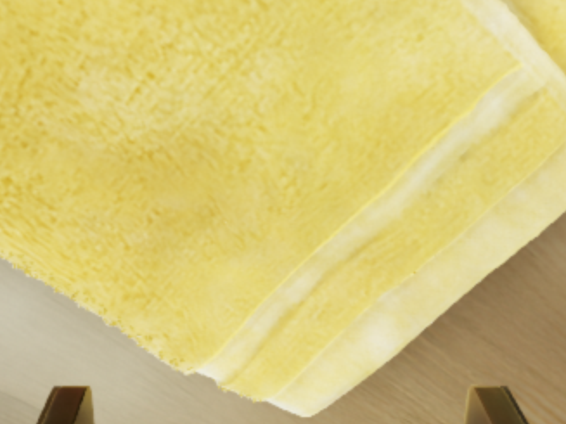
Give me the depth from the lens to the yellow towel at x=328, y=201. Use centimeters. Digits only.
20.8
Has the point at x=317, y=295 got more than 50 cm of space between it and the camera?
no
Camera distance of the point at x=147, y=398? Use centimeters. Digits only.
28.2
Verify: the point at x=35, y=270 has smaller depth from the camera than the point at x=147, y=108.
no
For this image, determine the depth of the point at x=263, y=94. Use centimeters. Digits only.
18.9
